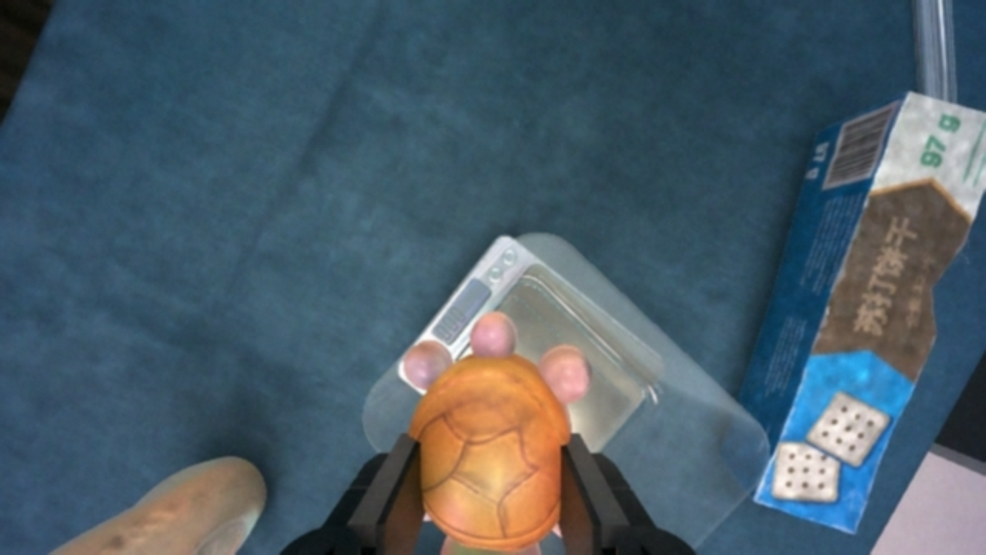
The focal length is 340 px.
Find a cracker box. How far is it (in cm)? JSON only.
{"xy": [852, 227], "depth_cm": 15.9}
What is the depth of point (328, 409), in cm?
20.7
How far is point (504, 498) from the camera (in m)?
0.082
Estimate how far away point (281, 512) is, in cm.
21.0
